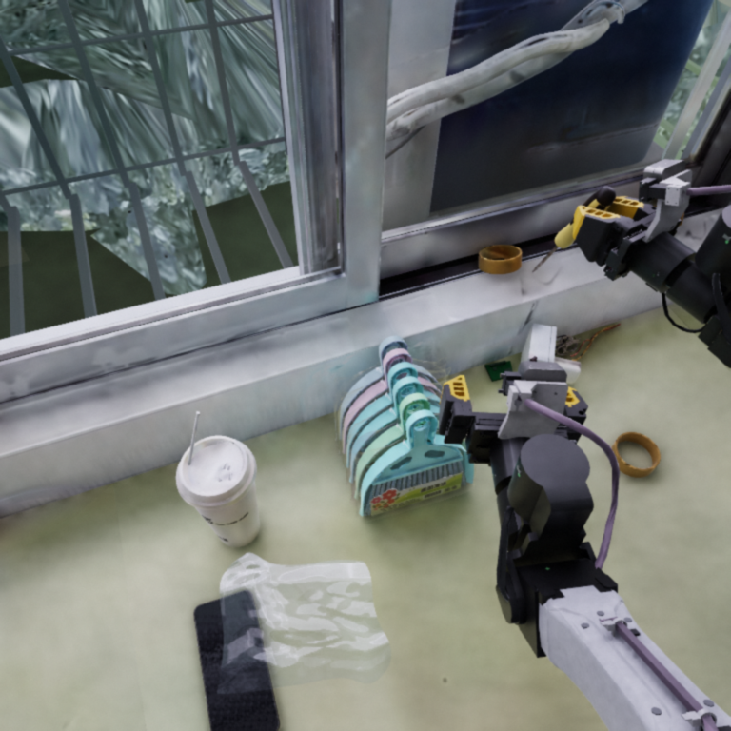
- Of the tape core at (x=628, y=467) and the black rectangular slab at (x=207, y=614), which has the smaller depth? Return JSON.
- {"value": "black rectangular slab"}
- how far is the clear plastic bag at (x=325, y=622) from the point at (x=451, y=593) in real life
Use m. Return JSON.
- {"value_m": 0.167}
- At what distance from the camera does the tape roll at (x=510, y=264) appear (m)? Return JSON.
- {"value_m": 0.919}
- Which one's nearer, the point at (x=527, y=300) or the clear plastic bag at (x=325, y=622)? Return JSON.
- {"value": "clear plastic bag at (x=325, y=622)"}
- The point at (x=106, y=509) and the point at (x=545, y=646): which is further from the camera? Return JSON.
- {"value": "point at (x=106, y=509)"}
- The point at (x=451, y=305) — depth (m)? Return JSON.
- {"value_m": 0.898}
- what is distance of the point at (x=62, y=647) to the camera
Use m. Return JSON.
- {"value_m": 0.718}
